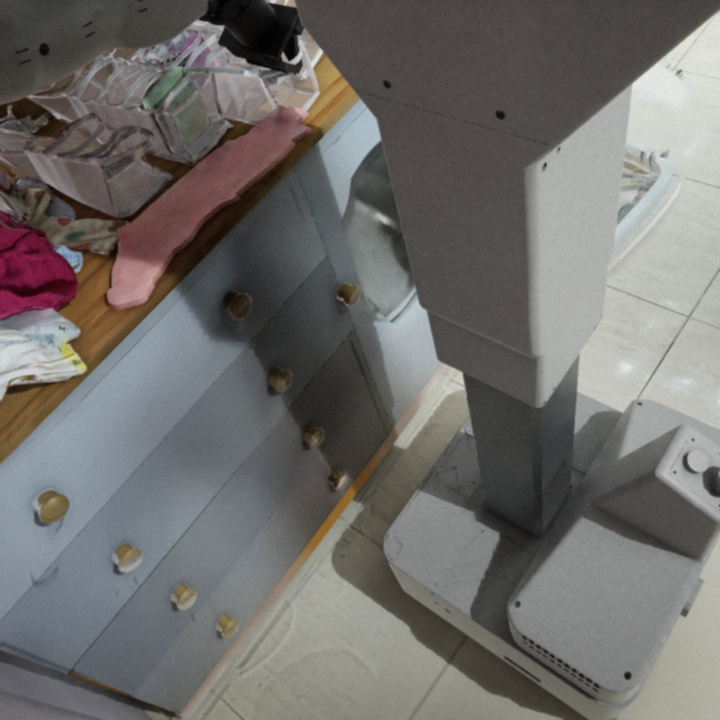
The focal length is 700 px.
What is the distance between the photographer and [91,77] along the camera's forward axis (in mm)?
1044

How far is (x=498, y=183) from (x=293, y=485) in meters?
0.90

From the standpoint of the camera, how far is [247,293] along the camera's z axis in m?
1.02

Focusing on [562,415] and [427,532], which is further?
[427,532]

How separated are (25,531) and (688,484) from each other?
82.4cm

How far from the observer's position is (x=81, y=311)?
874 mm

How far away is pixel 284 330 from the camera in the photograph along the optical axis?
112.6cm

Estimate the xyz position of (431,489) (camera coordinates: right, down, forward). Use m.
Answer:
(0.141, 0.255, 1.382)

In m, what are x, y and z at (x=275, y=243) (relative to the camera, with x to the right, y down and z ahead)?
(-0.123, -0.169, 1.023)

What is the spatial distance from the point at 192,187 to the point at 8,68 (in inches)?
14.87

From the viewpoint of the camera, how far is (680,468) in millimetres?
885

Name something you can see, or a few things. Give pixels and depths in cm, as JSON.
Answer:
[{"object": "pink cloth", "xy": [236, 174], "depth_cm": 94.0}, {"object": "clear empty organizer", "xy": [91, 156], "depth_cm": 91.5}, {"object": "rolled green garment", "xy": [160, 82], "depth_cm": 95.7}, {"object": "dresser bottom drawer", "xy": [233, 600], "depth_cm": 134.6}]

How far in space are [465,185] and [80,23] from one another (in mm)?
364

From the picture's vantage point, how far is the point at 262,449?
121.1 cm

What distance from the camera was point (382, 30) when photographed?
52.6 cm

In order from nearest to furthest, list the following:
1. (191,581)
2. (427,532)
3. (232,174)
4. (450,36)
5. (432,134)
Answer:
1. (450,36)
2. (432,134)
3. (232,174)
4. (191,581)
5. (427,532)

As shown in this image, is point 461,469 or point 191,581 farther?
point 461,469

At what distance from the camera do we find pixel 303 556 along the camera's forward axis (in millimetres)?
1530
